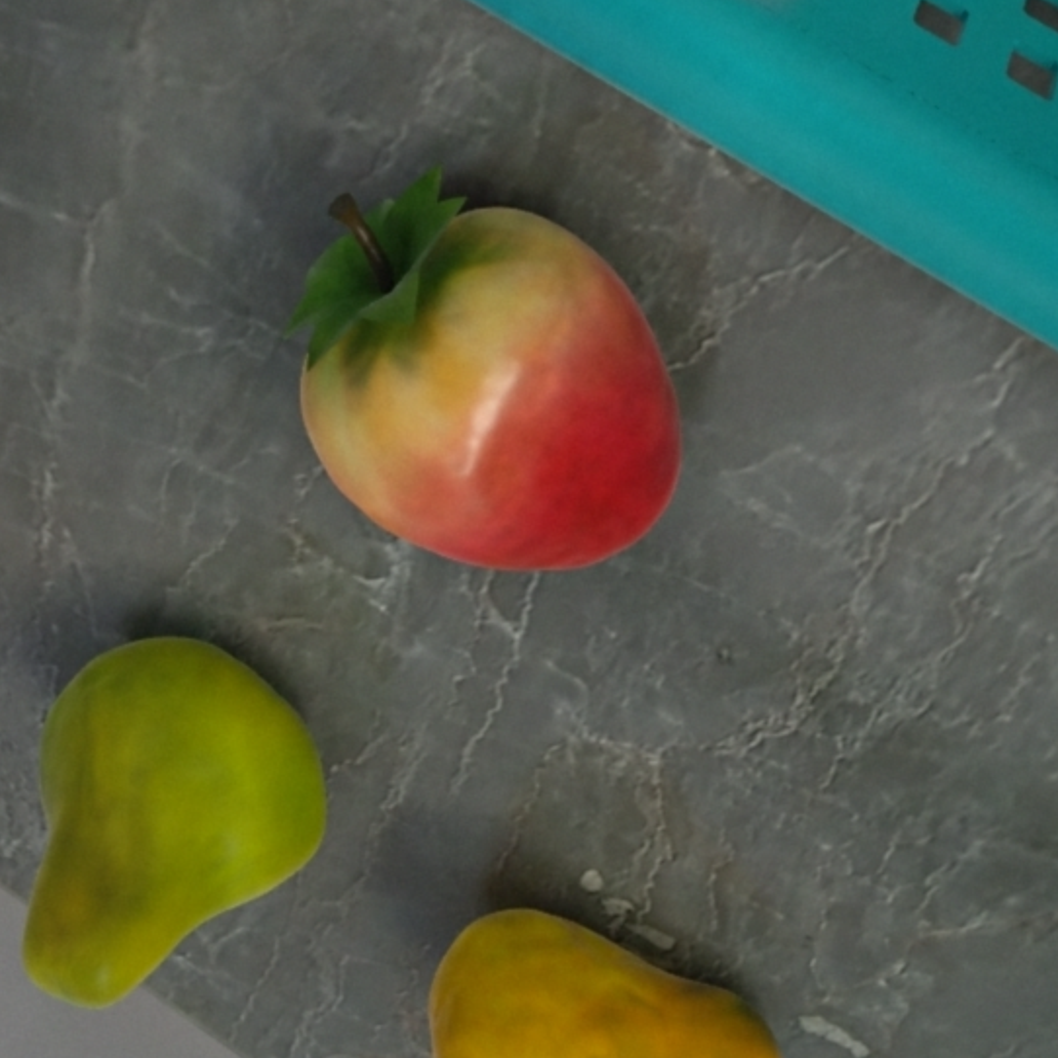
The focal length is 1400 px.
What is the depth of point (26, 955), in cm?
30.9
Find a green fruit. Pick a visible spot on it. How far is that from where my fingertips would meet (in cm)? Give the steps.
Where the fingertips would meet: at (402, 848), depth ≈ 8.9 cm
Green fruit: at (196, 820), depth ≈ 32.2 cm
Forward = object depth − fingertip depth = 32.2 − 8.9 = 23.3 cm
Right of the fingertips ≈ -3.9 cm
Down from the fingertips ≈ 7.8 cm
Straight-line distance = √(forward² + right² + down²) = √(23.3² + (-3.9)² + 7.8²) = 24.9 cm
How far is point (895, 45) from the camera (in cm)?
13.6
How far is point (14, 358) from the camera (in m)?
0.340
